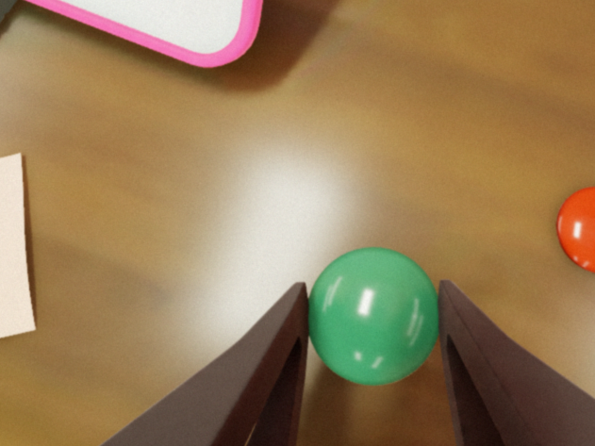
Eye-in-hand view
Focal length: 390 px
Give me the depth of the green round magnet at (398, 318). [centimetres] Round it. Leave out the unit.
10

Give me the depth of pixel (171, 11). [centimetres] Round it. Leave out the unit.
16

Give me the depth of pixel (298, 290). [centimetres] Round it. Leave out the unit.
10

